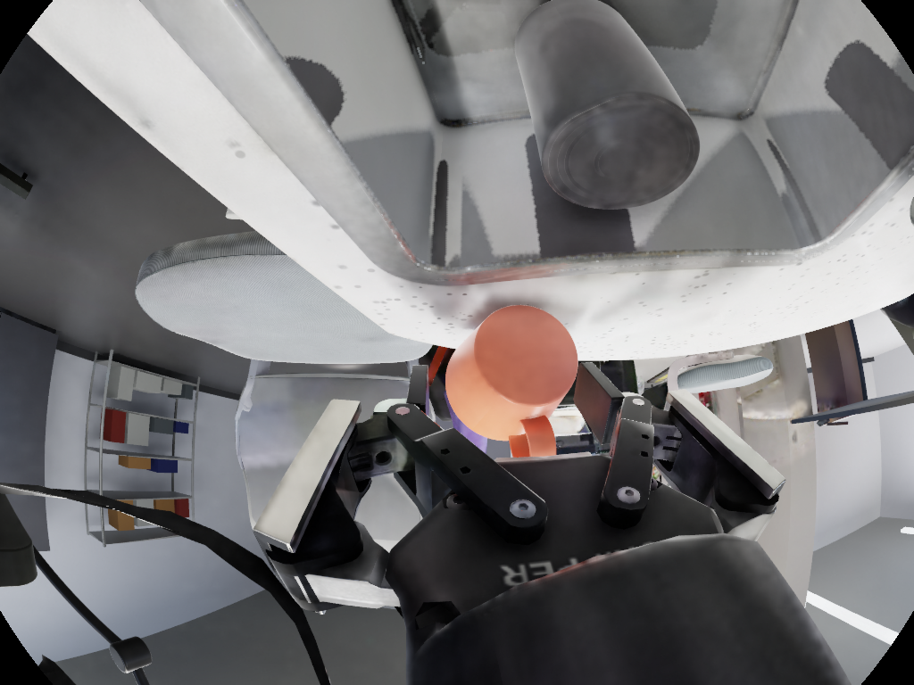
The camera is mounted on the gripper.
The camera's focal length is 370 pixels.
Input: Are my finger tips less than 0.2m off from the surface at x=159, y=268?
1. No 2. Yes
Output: 1. No
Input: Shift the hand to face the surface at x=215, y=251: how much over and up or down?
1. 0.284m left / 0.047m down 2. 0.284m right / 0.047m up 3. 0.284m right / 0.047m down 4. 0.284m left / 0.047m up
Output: 4. 0.284m left / 0.047m up
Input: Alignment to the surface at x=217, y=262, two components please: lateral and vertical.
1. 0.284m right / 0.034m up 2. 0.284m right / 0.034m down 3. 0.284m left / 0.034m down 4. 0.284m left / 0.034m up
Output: 4. 0.284m left / 0.034m up
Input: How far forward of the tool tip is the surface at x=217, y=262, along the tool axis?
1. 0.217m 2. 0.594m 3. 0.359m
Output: 1. 0.217m
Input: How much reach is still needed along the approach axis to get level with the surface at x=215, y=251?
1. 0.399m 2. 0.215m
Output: 2. 0.215m
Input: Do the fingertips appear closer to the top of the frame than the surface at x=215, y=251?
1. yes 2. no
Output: 2. no
